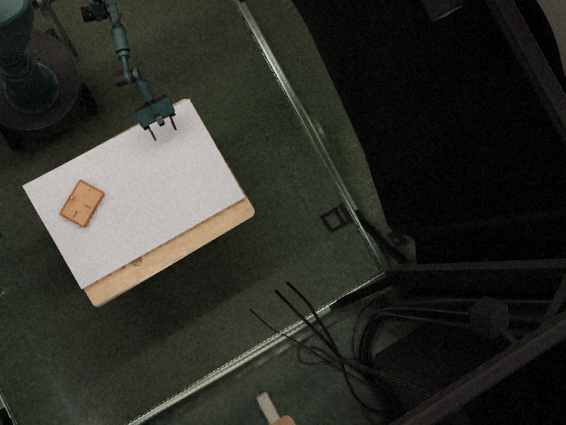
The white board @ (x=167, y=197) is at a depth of 307 cm.
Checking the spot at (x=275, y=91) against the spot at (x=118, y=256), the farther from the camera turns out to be the spot at (x=275, y=91).
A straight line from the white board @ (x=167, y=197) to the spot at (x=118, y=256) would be 33 cm long.
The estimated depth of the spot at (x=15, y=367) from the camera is 346 cm.
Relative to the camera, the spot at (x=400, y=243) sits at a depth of 385 cm.
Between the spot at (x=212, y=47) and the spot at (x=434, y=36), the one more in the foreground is the spot at (x=434, y=36).
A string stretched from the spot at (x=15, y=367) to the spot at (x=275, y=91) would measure 193 cm.
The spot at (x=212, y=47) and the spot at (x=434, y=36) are 171 cm apart.
